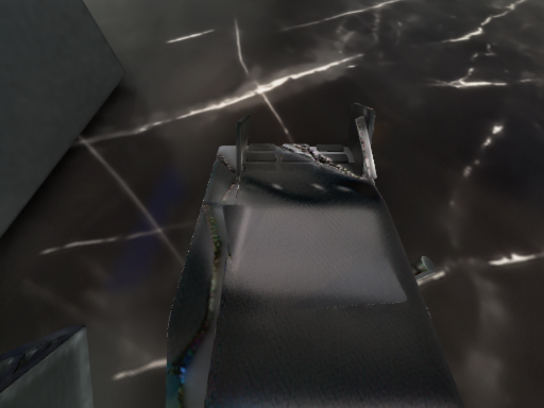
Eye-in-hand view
Report the depth value at the black card payment terminal at (357, 330). (in centimeters)
Answer: Approximately 6.8 cm.
Give the 3D distance separating the black card payment terminal at (357, 330) and pixel (402, 265). (in centimeters)
Answer: Approximately 2.8 cm.
Estimate the camera's range to pixel (253, 288). (in centimeters)
Answer: Approximately 7.6 cm.
How far away does pixel (402, 370) sit from the point where this was shot (centimeters)?
Answer: Approximately 6.2 cm.
How far away does pixel (173, 372) sit from the point where this was shot (centimeters)?
Answer: Approximately 7.2 cm.
What is the distance between the camera and pixel (402, 265) (centimeters)?
Answer: Approximately 8.1 cm.
Checking: how far is pixel (322, 355) from my camera right now (centimeters)?
Answer: Approximately 6.4 cm.
Calculate the distance from pixel (371, 213) to pixel (322, 355). (in centimeters)
Answer: Approximately 5.5 cm.
